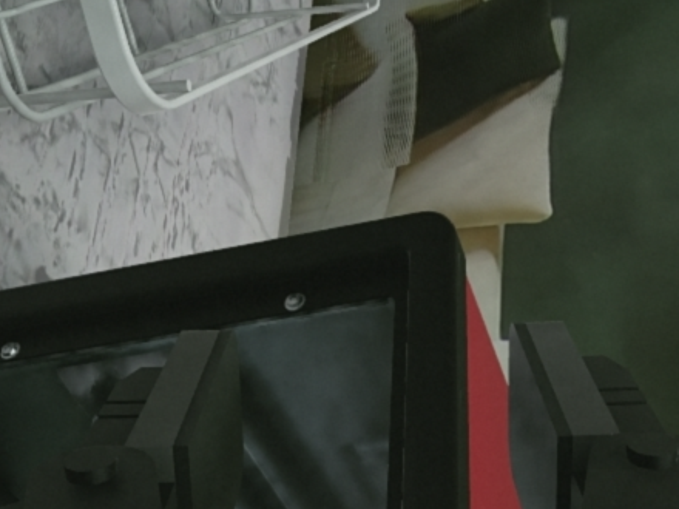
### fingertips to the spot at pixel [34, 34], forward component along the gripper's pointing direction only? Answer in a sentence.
The fingertips would come level with the spot at pixel [34, 34] after a forward move of 0.367 m.

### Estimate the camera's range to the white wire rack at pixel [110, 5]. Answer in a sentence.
As far as I can tell, the white wire rack is 0.351 m from the camera.

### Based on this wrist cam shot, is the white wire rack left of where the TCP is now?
yep

